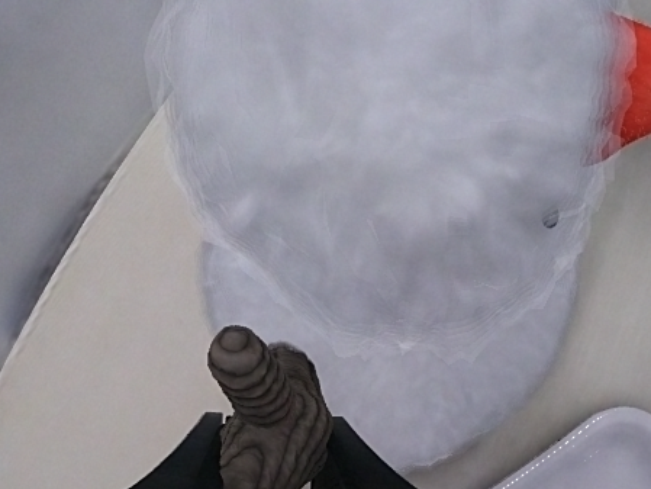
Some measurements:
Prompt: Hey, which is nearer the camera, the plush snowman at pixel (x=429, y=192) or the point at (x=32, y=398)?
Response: The nearer one is the plush snowman at pixel (x=429, y=192).

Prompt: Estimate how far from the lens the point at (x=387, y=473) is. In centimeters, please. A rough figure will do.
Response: I'd estimate 8 cm.

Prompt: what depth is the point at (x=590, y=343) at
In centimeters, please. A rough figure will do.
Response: Roughly 22 cm from the viewpoint.

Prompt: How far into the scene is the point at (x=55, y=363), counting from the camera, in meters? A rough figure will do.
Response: 0.27 m from the camera.

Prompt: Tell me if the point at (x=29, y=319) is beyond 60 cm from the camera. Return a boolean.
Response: False

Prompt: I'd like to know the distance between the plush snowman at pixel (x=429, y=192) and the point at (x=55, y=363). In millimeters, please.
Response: That's roughly 282 mm.

